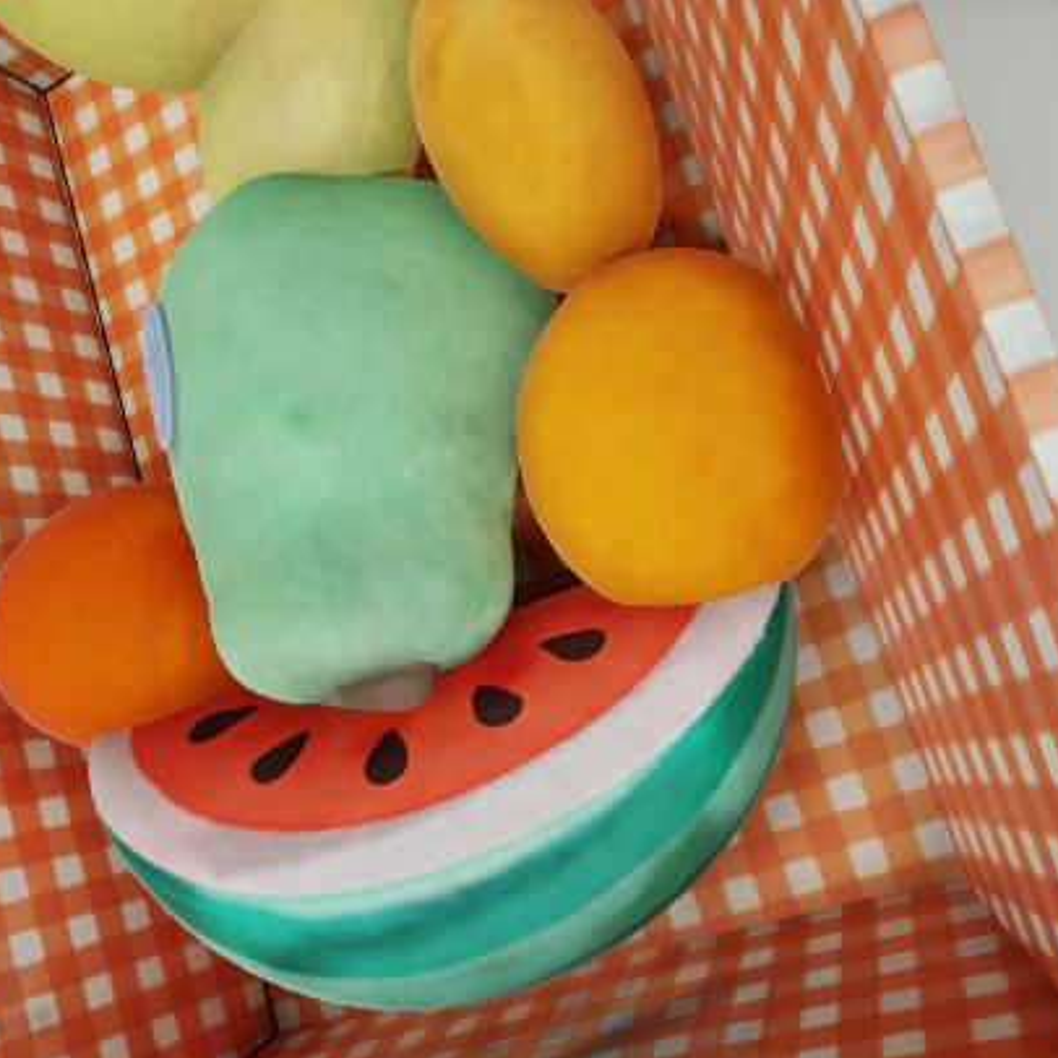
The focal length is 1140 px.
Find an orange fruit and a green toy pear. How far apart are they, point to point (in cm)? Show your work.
Orange fruit: at (738, 462), depth ≈ 14.6 cm
Green toy pear: at (355, 564), depth ≈ 15.4 cm
Offset in the image plane ≈ 5.2 cm
Depth offset = 15.4 - 14.6 = 0.8 cm
Total distance = √(offset in the image plane² + depth offset²) = √(5.2² + 0.8²) = 5.3 cm
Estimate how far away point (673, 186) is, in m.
0.20
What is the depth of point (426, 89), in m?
0.16
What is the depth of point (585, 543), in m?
0.16
